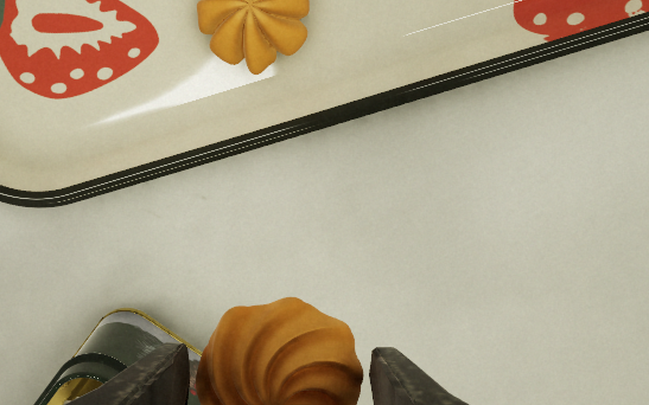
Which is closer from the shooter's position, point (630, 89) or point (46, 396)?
point (46, 396)

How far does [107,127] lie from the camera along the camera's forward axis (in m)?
0.23

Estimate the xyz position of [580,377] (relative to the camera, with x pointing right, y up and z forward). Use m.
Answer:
(0.117, -0.080, 0.273)

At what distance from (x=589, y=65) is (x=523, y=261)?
0.276 feet

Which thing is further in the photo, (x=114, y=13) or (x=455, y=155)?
(x=455, y=155)

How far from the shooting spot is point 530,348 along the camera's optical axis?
0.27 meters

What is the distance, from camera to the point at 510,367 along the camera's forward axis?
0.887 feet

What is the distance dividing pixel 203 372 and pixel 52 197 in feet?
0.38

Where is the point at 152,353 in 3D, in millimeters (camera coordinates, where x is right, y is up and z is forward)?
(-39, -35, 132)

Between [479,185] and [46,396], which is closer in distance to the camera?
[46,396]

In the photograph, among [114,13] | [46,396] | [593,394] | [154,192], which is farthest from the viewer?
[593,394]

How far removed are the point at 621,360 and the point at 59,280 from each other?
0.25 meters

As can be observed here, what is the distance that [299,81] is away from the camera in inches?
9.14

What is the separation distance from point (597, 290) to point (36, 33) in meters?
0.26

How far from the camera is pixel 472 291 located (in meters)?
0.26

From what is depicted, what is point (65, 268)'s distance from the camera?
25.0cm

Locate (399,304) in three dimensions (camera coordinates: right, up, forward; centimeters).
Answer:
(3.3, -4.5, 26.1)

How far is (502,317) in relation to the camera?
0.27 meters

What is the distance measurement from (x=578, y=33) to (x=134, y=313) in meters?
0.21

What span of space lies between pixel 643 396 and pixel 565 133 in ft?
0.43

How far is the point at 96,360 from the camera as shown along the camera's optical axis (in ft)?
0.68

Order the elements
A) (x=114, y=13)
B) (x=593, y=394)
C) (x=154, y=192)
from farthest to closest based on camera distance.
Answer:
(x=593, y=394), (x=154, y=192), (x=114, y=13)

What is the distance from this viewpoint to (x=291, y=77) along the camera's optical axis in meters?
0.23
